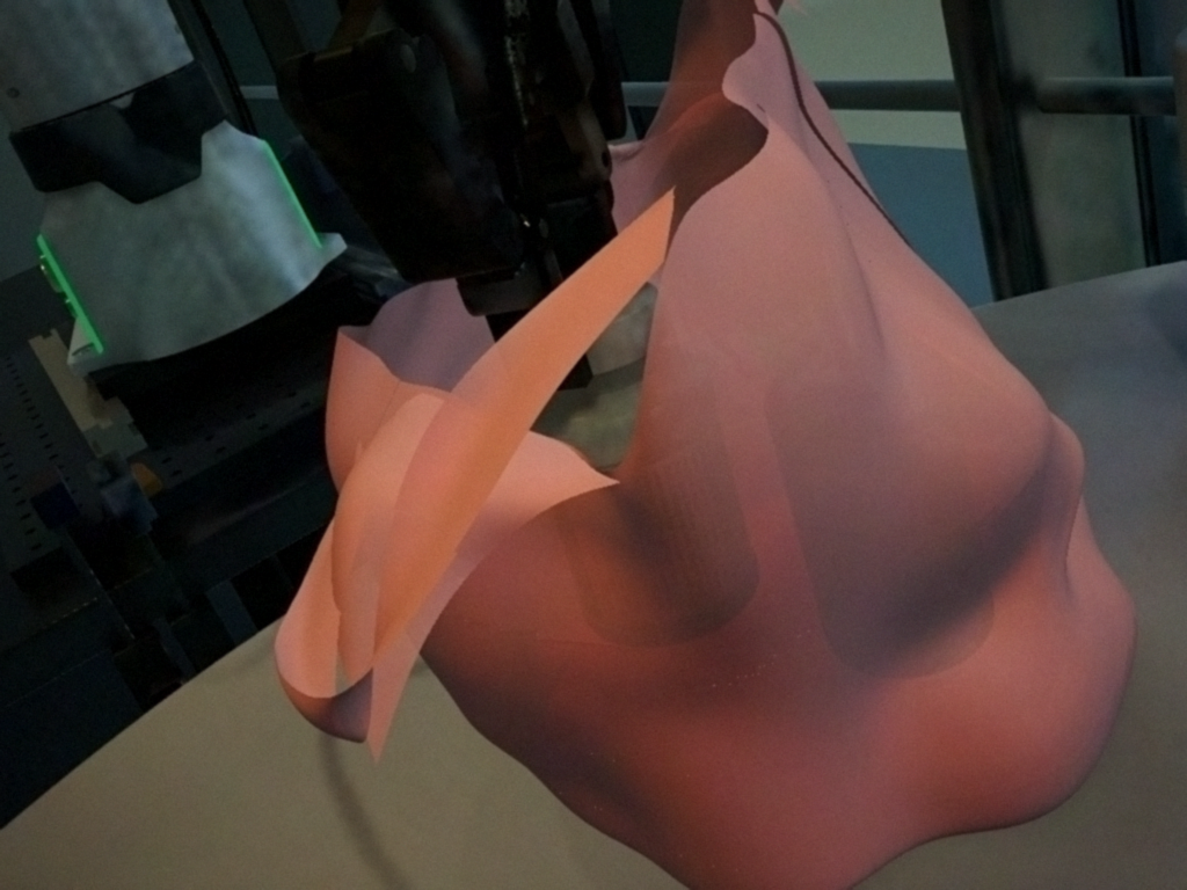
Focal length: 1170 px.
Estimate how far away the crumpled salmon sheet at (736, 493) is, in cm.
22.9
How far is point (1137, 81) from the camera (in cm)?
107.9
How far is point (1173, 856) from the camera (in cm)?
25.7
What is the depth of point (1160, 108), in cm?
106.1
